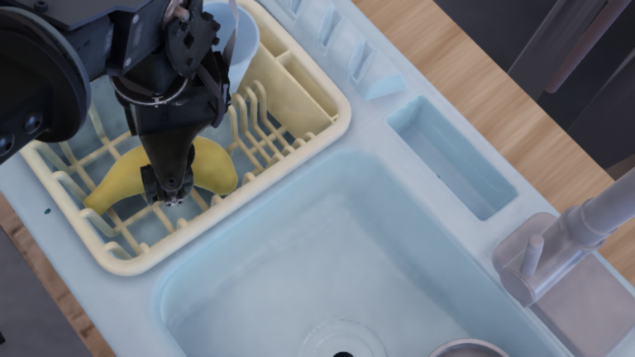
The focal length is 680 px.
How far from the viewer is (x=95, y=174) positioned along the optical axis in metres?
0.475

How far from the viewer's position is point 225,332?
0.443m

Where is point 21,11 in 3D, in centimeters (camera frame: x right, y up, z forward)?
(-9.9, 5.6, 22.9)

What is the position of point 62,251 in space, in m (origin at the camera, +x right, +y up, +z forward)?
(-0.149, -0.043, 0.398)

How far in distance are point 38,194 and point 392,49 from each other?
25.1cm

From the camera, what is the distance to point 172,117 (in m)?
0.382

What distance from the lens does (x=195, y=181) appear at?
0.452 meters

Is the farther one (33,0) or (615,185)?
(615,185)

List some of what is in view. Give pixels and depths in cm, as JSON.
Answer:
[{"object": "yellow dish rack", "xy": [279, 83], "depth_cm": 46.2}, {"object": "toy faucet spout", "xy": [612, 201], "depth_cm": 33.8}]

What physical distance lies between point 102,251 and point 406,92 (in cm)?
22.2

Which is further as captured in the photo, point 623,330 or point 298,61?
point 298,61

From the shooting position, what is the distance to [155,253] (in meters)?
0.394

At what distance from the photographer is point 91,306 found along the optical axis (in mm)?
387

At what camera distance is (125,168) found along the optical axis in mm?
442

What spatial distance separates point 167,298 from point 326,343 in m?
0.109

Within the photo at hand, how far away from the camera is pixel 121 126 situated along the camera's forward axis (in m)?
0.491

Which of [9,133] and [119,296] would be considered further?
[119,296]

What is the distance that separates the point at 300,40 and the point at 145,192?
153mm
